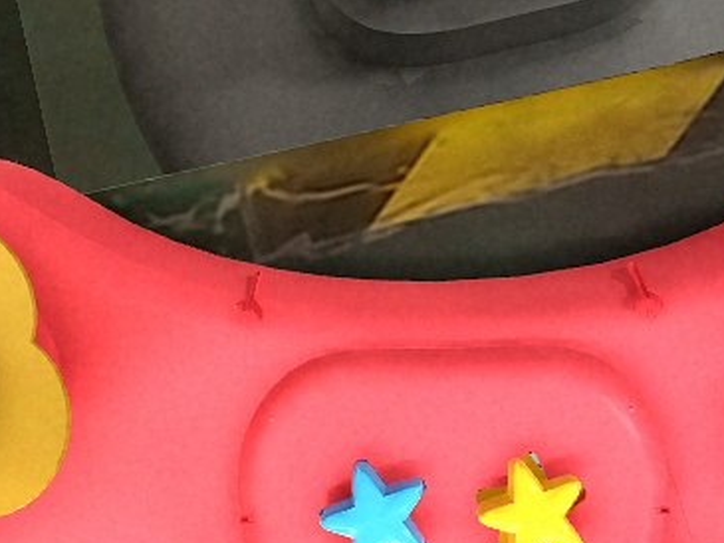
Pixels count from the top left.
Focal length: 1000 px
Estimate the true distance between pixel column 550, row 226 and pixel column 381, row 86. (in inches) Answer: 17.7
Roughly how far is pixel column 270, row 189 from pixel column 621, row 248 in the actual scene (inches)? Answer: 3.6
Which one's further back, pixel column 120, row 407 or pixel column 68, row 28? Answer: pixel column 68, row 28
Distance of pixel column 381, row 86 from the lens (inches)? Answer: 26.9
